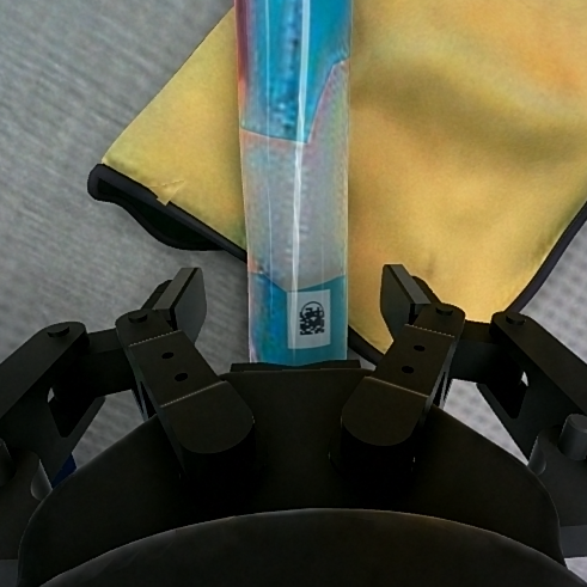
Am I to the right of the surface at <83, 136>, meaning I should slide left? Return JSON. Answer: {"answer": true}
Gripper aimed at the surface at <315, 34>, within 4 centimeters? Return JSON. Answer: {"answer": false}
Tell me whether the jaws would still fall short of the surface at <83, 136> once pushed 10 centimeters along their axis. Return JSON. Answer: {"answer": false}
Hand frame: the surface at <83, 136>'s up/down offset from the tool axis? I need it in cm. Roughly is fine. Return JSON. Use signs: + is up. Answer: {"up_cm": 5}
